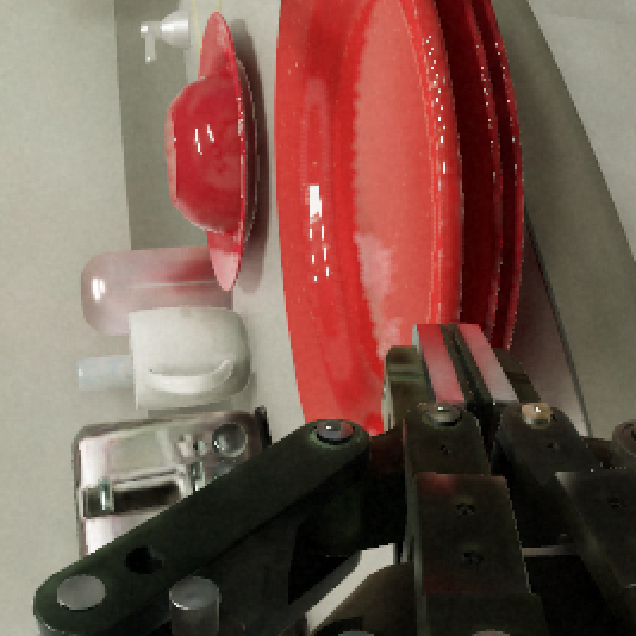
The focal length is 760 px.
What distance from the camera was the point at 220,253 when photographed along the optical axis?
742mm

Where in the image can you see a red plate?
(344, 194)

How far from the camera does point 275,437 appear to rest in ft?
2.137

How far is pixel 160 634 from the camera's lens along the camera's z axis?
0.084 m

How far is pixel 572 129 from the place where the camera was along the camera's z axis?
26.2cm

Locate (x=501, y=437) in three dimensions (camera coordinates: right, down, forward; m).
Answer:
(0.030, 0.020, 0.122)

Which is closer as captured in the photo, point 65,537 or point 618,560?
point 618,560

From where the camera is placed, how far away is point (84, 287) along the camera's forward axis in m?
0.769

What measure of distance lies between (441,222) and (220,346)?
541mm

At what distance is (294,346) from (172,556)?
1.034 ft

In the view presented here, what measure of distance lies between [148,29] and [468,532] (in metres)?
0.996

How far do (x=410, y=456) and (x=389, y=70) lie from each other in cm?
19.6

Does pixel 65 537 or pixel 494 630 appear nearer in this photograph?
pixel 494 630

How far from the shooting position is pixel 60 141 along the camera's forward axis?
972mm

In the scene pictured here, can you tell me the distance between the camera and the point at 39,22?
1.043m

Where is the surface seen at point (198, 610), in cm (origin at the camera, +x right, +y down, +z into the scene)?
(-1.3, 3.3, 8.1)

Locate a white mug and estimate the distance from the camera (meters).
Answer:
(196, 341), 0.697 meters

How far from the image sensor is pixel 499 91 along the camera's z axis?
20.7 cm
